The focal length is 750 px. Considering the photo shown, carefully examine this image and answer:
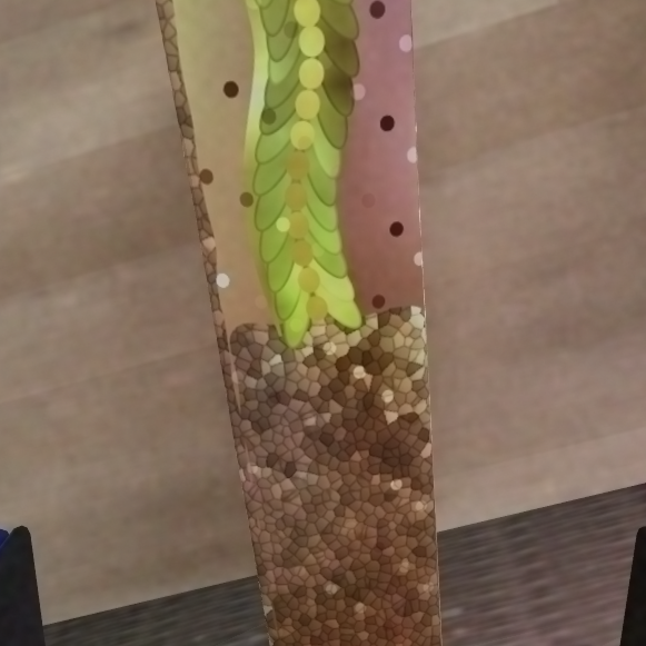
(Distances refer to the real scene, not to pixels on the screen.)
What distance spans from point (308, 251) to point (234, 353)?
20 millimetres

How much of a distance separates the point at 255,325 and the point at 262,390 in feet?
0.036

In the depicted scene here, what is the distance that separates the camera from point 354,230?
110mm

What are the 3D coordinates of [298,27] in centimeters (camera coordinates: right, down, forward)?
(-0.3, -3.9, 10.1)

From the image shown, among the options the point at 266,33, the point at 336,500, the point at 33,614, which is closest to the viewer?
the point at 33,614

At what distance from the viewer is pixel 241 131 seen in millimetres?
105

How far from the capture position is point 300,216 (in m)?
0.109

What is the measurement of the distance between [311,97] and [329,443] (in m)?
0.053

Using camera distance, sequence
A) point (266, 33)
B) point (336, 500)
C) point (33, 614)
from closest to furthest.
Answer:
point (33, 614) → point (266, 33) → point (336, 500)

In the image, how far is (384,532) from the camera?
12.5 centimetres

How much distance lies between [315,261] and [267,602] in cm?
6.2

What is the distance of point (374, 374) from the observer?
117 mm

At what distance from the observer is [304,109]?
10.4 centimetres

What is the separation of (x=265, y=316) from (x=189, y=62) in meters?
0.037

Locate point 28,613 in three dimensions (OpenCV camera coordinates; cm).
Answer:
(-3.1, 3.0, 7.6)

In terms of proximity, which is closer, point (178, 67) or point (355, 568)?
point (178, 67)

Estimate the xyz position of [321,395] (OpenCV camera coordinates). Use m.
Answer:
(0.000, 0.011, 0.117)

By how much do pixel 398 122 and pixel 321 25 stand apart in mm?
17

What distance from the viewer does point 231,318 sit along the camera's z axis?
0.114m

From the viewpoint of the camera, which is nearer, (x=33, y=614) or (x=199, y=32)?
(x=33, y=614)

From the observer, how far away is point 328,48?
0.335 feet

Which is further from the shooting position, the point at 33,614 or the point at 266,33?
the point at 266,33

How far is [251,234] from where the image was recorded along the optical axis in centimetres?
11.0
